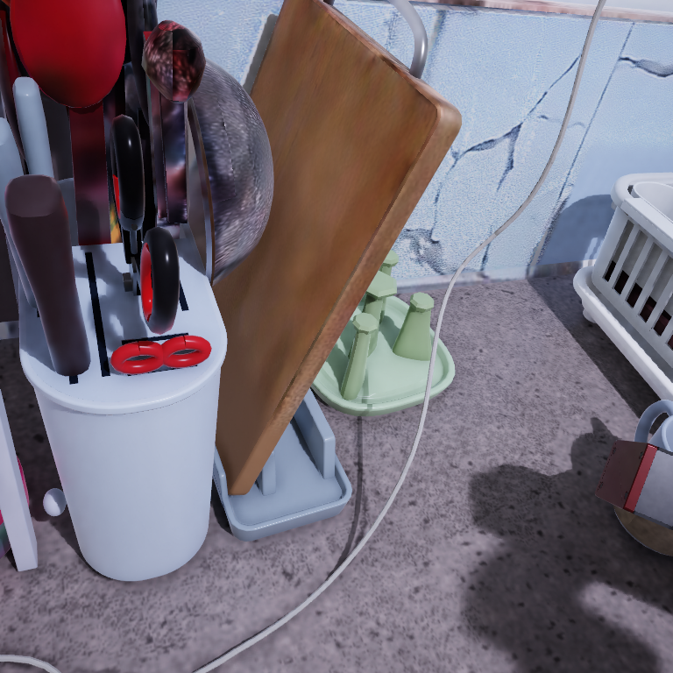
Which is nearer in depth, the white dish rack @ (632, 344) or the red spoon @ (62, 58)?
The red spoon.
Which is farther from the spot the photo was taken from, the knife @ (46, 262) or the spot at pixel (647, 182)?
The spot at pixel (647, 182).
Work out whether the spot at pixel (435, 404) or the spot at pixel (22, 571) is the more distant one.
The spot at pixel (435, 404).
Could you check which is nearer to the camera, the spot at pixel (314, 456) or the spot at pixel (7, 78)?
The spot at pixel (7, 78).
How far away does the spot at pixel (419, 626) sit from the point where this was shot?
Roughly 43.9 centimeters.
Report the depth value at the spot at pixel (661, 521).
Roughly 37.1 centimeters.
